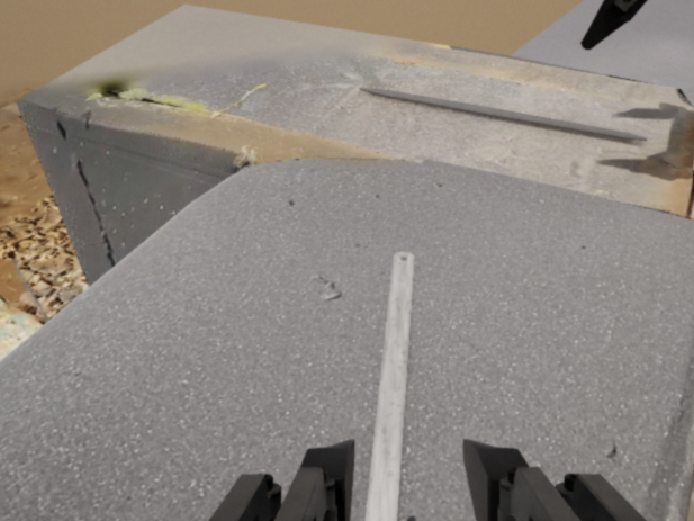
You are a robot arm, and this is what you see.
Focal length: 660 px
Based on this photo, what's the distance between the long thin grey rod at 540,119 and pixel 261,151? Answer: 22.9cm
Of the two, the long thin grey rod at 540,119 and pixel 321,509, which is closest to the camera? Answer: Pixel 321,509
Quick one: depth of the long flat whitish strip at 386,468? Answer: 29.5cm
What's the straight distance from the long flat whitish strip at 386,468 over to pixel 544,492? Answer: 16.9cm
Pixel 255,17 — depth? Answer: 77.0cm
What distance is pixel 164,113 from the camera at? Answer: 58.6cm
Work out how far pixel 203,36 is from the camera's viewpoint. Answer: 72.8cm
